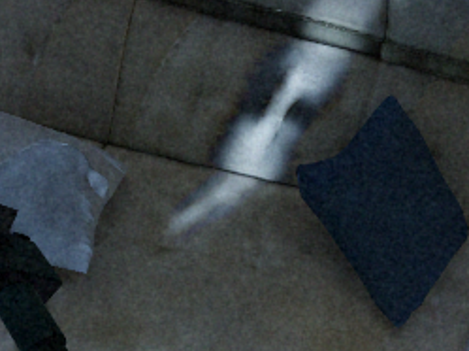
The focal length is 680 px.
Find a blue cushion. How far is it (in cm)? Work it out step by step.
Position in the image: (420, 219)
Opposite edges: (347, 145), (439, 277)
Apparent span = sqrt((439 - 347)^2 + (277 - 145)^2) = 161 px
Physical span ≈ 36.6 cm
Distance from the camera = focal length * physical span / apparent span = 680 * 36.6 / 161 = 154.6 cm
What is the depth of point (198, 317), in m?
1.403
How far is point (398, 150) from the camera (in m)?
1.577
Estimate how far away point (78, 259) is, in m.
1.311
